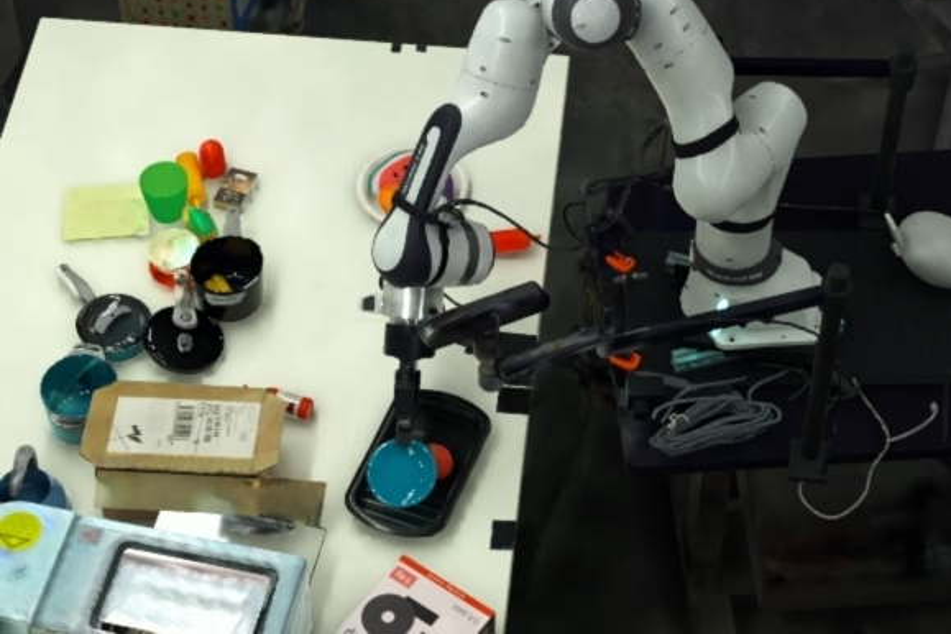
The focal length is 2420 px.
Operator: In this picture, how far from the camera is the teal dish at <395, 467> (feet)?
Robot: Around 11.3 ft.
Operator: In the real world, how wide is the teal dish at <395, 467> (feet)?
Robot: Around 0.3 ft.
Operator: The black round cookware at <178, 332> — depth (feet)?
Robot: Around 12.0 ft.
